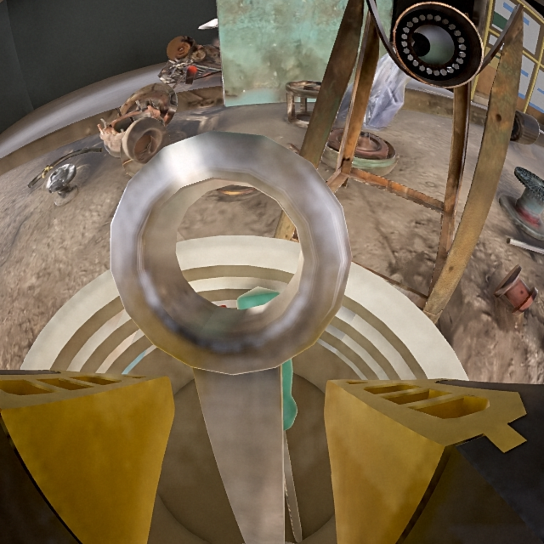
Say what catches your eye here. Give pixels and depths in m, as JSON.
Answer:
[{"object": "rusty brown metal stand", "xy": [487, 168], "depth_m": 0.227}, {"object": "grey spool", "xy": [524, 205], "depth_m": 0.627}, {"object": "rusty pump casing", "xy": [138, 116], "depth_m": 0.864}, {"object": "silver ring spanner", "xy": [297, 318], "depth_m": 0.051}, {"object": "dark metal cylinder", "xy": [454, 65], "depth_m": 0.184}, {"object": "shiny metal fitting", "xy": [70, 171], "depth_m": 0.698}]

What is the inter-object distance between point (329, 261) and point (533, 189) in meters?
1.00

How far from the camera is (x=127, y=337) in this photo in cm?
18.5

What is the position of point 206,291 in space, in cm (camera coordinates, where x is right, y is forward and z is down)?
(-5.0, 19.7, 1.5)

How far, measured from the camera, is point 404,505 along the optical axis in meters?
0.02

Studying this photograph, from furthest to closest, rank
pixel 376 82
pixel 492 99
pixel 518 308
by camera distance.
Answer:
pixel 376 82 > pixel 518 308 > pixel 492 99

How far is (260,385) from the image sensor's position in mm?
61

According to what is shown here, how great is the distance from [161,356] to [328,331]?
0.15m

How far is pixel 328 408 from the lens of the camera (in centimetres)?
7.0

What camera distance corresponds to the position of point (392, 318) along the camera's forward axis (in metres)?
0.14

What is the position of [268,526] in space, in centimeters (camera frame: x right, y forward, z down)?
(-0.2, 8.4, 11.9)

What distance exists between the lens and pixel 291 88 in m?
0.88

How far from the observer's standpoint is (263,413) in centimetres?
6.4

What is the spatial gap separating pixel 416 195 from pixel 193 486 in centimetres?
74.7

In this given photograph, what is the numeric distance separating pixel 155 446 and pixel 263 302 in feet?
0.38

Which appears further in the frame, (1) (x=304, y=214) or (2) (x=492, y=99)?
(2) (x=492, y=99)

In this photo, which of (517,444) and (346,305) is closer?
(517,444)

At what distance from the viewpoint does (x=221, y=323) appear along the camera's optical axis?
0.198 ft
